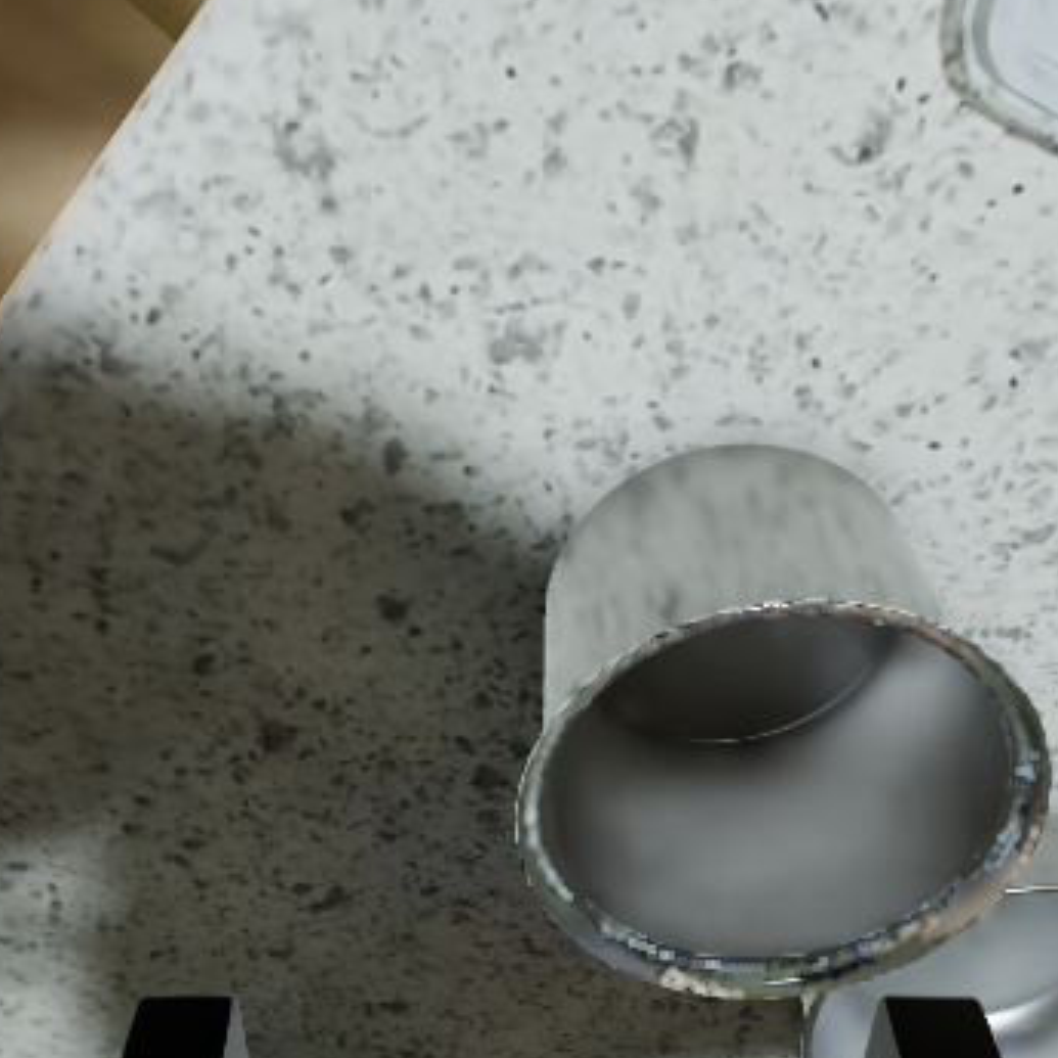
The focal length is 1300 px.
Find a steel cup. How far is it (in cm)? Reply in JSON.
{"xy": [688, 808], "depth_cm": 32.6}
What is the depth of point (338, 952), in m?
0.399
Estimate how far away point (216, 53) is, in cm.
25.2
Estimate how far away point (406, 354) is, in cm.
28.5
